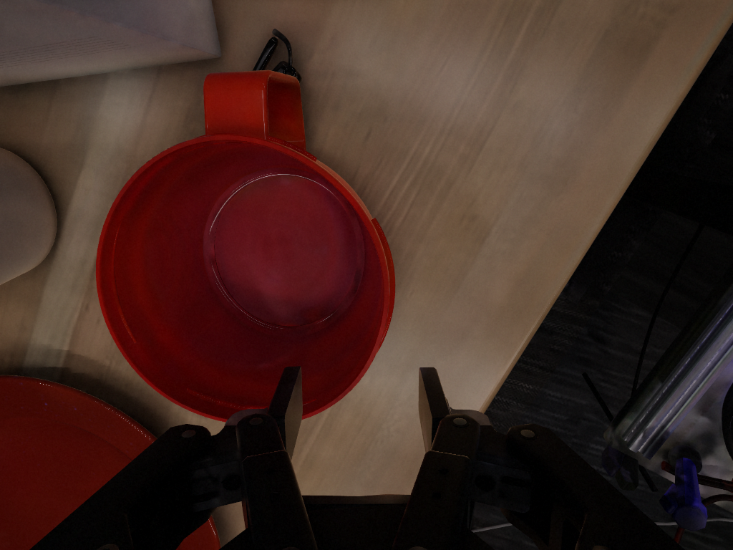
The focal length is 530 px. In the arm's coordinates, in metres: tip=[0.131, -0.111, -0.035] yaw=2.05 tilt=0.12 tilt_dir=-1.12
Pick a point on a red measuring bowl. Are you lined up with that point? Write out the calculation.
Red measuring bowl: at (218, 296)
Spot straight below the gripper: (372, 346)
Error right in the image ≈ -0.102 m
Error up in the image ≈ -0.002 m
Image right, in the arm's axes = (cos(yaw), sin(yaw)) = (cos(2.05), sin(2.05)) = (-0.461, 0.887)
Image up, in the arm's axes = (-sin(yaw), cos(yaw)) = (-0.887, -0.461)
Move = error right * image right + error up * image up = -0.102 * (-0.461, 0.887) + (-0.002) * (-0.887, -0.461) = (0.049, -0.090) m
Goal = tip + move = (0.131, -0.111) + (0.049, -0.090) = (0.180, -0.201) m
Distance to move = sqrt(0.049^2 + (-0.090)^2) = 0.102 m
Lined up (within 0.02 m)? 0.102 >= 0.02, so no
